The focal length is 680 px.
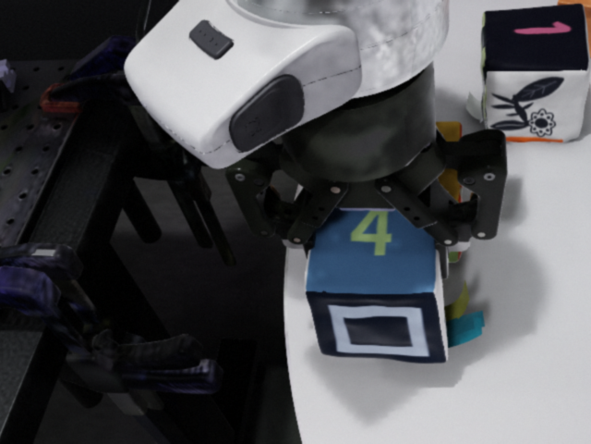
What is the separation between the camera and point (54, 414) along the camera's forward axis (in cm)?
130.8

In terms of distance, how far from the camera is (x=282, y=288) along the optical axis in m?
1.389

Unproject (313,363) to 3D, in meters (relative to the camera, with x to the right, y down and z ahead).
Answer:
(0.013, 0.098, 0.474)

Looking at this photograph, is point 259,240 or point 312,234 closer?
point 312,234

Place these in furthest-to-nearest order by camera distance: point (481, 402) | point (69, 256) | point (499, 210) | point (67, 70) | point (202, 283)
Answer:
point (202, 283) > point (67, 70) > point (69, 256) > point (481, 402) > point (499, 210)

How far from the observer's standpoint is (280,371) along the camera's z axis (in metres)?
1.280

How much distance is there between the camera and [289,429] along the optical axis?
121.1cm

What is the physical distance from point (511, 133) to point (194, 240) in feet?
3.399

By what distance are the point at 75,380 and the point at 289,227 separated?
0.252 metres

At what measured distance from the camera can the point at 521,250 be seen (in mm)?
496

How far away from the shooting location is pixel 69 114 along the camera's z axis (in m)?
0.599

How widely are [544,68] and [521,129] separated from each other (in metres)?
0.062

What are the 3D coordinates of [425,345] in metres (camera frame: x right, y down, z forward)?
(0.077, 0.073, 0.404)

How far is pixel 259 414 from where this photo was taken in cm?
123.7

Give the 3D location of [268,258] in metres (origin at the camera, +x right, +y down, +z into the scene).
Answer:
(-0.057, 0.077, 1.438)

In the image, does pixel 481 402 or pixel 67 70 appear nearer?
pixel 481 402

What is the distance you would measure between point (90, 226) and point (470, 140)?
32.3 cm

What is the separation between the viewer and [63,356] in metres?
0.504

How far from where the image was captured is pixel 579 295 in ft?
1.528

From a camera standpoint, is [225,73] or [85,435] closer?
[225,73]

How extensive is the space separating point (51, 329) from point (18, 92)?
26.0 centimetres

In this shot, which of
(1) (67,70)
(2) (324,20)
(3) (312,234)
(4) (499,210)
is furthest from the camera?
(1) (67,70)
